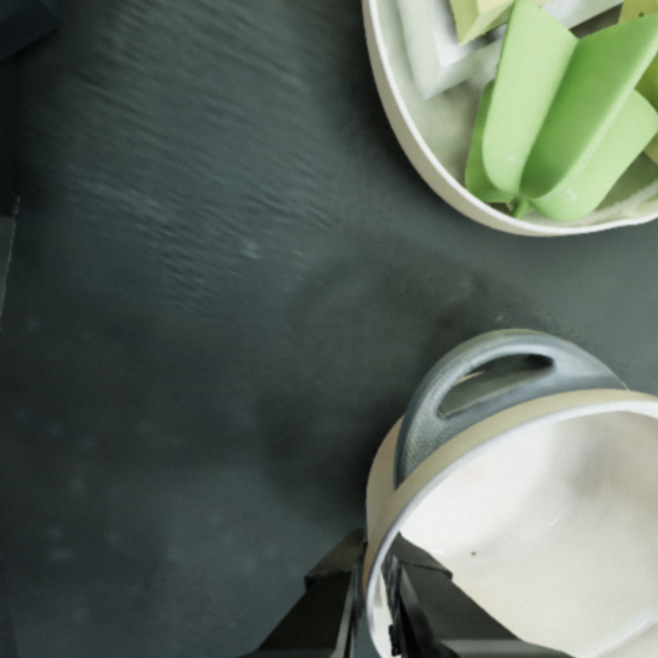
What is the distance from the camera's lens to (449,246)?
12.9 centimetres

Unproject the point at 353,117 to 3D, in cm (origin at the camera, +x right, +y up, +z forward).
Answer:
(1.0, 6.2, 12.6)

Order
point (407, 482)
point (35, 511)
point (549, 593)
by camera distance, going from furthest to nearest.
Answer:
point (35, 511) > point (549, 593) > point (407, 482)

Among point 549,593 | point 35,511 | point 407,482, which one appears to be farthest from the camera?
point 35,511

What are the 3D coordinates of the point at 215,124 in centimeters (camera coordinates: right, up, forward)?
(-3.4, 5.8, 12.8)

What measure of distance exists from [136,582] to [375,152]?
218 mm

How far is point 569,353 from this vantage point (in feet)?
0.237

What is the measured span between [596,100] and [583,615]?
166 millimetres

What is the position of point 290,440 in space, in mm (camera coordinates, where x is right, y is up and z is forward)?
(-16, -53, 138)

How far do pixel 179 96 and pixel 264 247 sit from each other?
0.154 ft

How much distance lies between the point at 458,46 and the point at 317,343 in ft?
0.302

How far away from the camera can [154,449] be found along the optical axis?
0.459ft

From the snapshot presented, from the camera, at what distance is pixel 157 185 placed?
130mm

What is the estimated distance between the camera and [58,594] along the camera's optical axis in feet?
0.490

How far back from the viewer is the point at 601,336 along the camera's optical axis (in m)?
0.131

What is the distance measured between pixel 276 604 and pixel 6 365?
0.530ft

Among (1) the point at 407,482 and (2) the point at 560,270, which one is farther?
(2) the point at 560,270

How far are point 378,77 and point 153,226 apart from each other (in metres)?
0.084

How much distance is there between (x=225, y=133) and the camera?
5.04 inches

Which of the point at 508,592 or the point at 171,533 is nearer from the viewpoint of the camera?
the point at 508,592

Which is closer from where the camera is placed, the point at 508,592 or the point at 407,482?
the point at 407,482

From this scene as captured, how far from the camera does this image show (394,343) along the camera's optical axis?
13.3cm

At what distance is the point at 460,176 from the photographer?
4.78 inches
